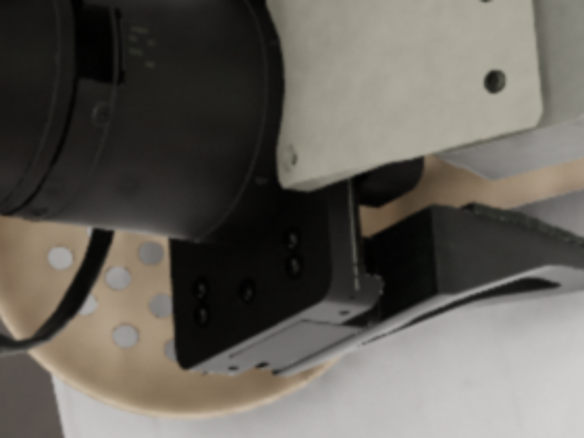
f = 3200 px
The distance from the camera to point x=308, y=171 is 67.4 cm.
Point x=148, y=256 appears at a camera distance of 82.2 cm.
The range from the camera to point x=294, y=135 is 67.9 cm.
Of point x=356, y=79 and point x=34, y=293, the one nearer the lens is point x=356, y=79.
In this image, the depth of point x=48, y=299 is roughly 78.0 cm.
